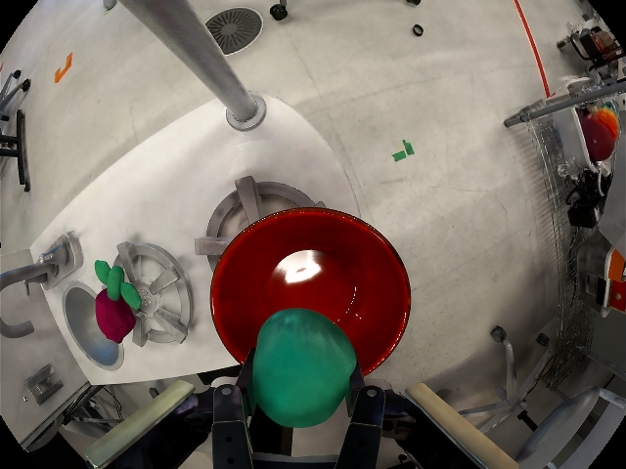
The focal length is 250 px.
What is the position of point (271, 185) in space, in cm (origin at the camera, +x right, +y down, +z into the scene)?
(-4.0, -4.8, 23.5)

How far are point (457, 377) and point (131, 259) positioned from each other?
3.594 ft

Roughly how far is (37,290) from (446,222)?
1.041 metres

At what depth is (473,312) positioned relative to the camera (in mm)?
729

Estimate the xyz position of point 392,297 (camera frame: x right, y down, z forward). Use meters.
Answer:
(0.066, 0.053, 0.196)

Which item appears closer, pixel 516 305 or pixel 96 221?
pixel 96 221

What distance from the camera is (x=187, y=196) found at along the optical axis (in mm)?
247

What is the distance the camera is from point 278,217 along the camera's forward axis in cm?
17.1

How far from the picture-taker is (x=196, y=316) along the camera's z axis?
0.868 feet

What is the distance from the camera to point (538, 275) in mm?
718

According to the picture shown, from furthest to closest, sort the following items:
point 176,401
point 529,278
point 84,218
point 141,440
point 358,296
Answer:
point 529,278 → point 84,218 → point 358,296 → point 176,401 → point 141,440

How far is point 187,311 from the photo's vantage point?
9.90 inches

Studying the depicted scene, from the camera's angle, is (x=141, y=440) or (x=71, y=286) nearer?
(x=141, y=440)

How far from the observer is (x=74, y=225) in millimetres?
251

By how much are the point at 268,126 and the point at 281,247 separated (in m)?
0.127

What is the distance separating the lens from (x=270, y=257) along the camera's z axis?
22.0cm

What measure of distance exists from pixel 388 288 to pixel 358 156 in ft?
1.766
